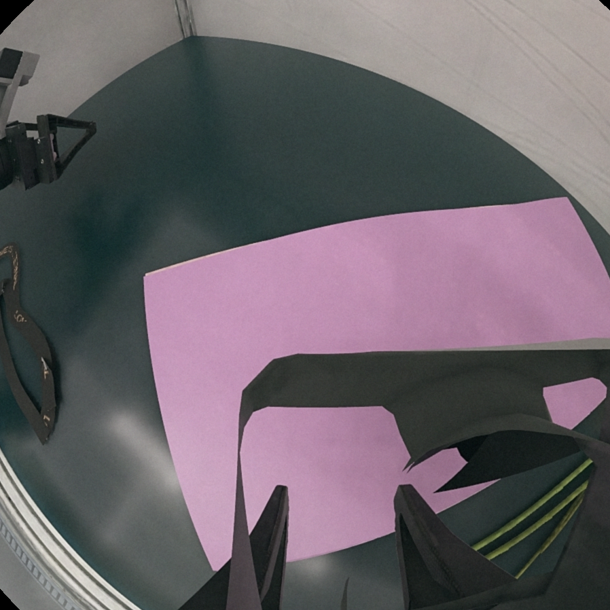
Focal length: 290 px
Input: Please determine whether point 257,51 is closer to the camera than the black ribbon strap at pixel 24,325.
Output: no
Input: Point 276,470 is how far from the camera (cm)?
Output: 17.9
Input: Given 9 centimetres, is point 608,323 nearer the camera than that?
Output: no
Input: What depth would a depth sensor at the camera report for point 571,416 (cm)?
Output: 18.6
